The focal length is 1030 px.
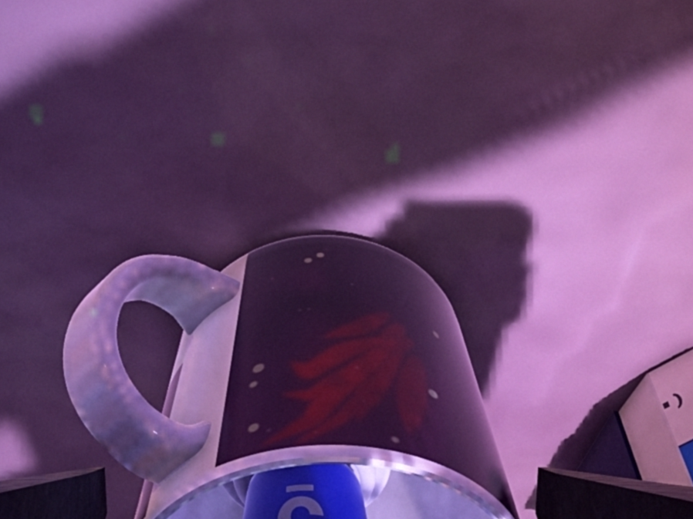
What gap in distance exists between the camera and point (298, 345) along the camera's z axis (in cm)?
19.9

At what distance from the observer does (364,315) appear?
20.9 centimetres

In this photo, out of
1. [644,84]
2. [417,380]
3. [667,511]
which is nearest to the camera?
[667,511]

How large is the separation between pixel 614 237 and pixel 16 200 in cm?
13.9

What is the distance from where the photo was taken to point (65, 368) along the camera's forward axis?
18.6 cm

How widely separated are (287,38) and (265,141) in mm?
25

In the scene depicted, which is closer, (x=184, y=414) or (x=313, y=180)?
(x=184, y=414)

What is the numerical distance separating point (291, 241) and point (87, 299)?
0.177ft

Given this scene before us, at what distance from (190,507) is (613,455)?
0.11 m

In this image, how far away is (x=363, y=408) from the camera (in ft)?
0.60

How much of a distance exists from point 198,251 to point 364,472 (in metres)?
0.07

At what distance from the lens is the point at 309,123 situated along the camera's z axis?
223mm

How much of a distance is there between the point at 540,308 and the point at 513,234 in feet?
0.08

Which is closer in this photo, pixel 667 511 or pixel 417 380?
pixel 667 511

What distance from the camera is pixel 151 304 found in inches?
9.84

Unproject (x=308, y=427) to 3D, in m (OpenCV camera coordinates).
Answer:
(-0.007, 0.029, 0.178)

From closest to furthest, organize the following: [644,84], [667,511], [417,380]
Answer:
[667,511]
[417,380]
[644,84]

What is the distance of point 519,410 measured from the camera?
0.903 ft

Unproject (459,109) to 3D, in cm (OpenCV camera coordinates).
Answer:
(2.4, -3.2, 22.2)

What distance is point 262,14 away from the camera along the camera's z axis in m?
0.21

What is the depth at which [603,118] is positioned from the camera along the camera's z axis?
8.84 inches

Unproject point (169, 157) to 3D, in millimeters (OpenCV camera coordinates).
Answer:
(-39, -23, 226)

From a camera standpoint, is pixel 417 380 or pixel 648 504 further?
pixel 417 380
